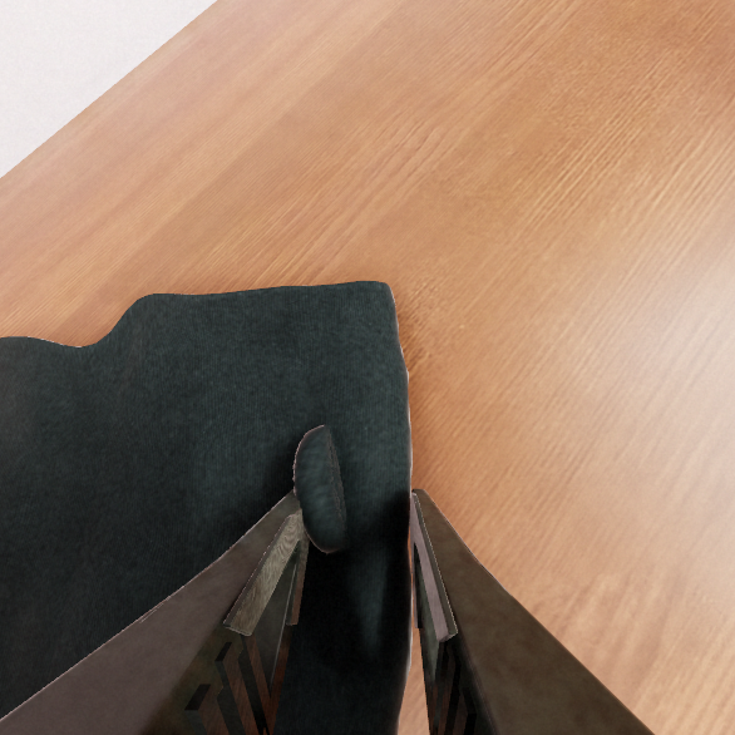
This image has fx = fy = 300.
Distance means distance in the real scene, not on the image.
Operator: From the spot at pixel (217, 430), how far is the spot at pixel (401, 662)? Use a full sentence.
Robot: The spot at pixel (217, 430) and the spot at pixel (401, 662) sit about 9 centimetres from each other.
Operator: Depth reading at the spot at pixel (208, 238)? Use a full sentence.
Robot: The distance between the lens and the spot at pixel (208, 238) is 17 centimetres.
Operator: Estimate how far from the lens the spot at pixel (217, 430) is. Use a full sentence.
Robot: The image puts the spot at pixel (217, 430) at a depth of 11 centimetres.
